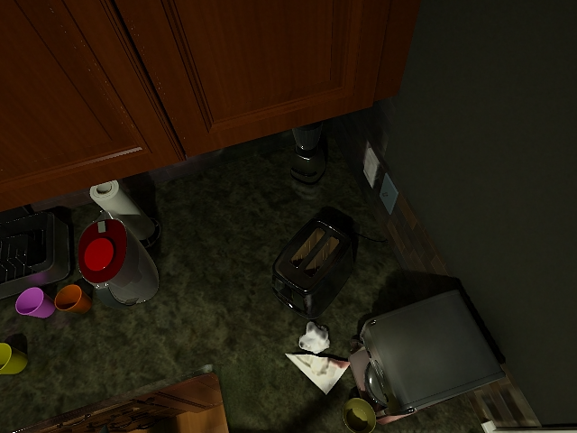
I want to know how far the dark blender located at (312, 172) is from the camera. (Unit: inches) ~51.1 in
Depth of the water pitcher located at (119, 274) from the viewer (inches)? ~37.9 in
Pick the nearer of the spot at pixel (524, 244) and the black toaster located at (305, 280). the spot at pixel (524, 244)
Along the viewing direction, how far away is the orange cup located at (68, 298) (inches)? ~45.1 in
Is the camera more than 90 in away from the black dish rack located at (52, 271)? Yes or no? no
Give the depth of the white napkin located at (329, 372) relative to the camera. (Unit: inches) ~39.7 in
